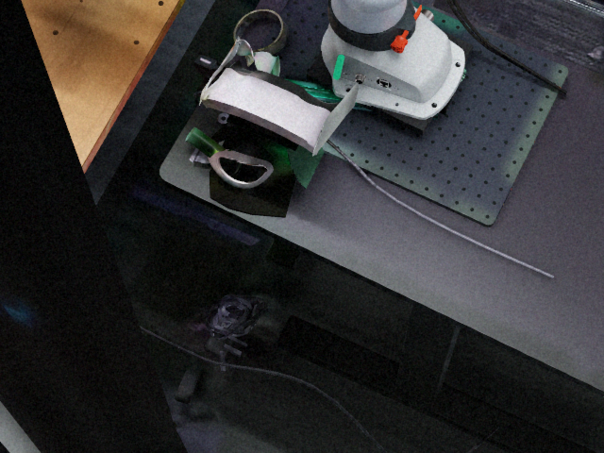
Tell me the distance from the camera to the white curved band seen at column 276, row 109. Use meters. Number only. 1.91
Say how much deeper the round tape roll seen at column 281, row 43 sits than point column 42, row 187. Use meters. Number only. 1.01
I'd like the distance from the camera to point column 116, row 348. Use meters. Number only. 1.57
Depth reading at point column 334, row 332? Use meters. Number only. 2.91
Is distance camera to point column 300, row 435 smaller than 1 meter? (yes/no) no
What's the depth to point column 511, row 320? Use meters. Number only. 2.03
If I drew a straight line from the round tape roll seen at column 281, row 43 to the white curved band seen at column 276, row 109, how long would it be? Use meters. Number only. 0.29
Report the depth value at point column 304, row 129. Use meters. Number only. 1.91
